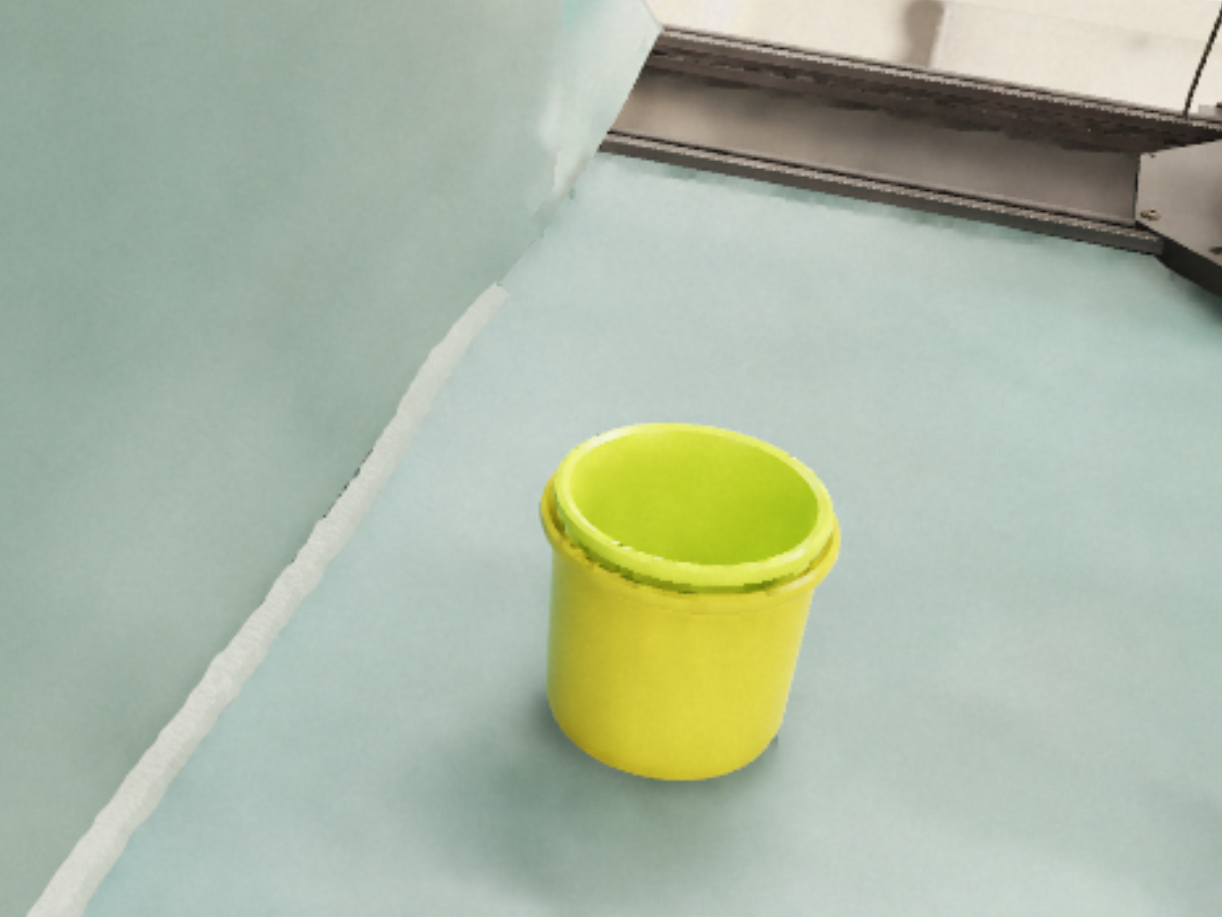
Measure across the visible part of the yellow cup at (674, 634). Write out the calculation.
Physical size: about 7.1 cm
Opposite edges: (549, 616), (798, 653)
Apparent size = sqrt((798 - 549)^2 + (653 - 616)^2) = 252 px
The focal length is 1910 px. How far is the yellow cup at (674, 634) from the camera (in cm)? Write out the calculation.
Depth = focal length * physical size / apparent size = 1910 * 7.1 / 252 = 53.8 cm
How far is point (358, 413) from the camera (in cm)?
69.1
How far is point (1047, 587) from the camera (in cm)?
64.1
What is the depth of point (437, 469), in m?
0.681
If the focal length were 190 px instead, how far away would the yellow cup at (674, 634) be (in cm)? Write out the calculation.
Depth = focal length * physical size / apparent size = 190 * 7.1 / 252 = 5.4 cm
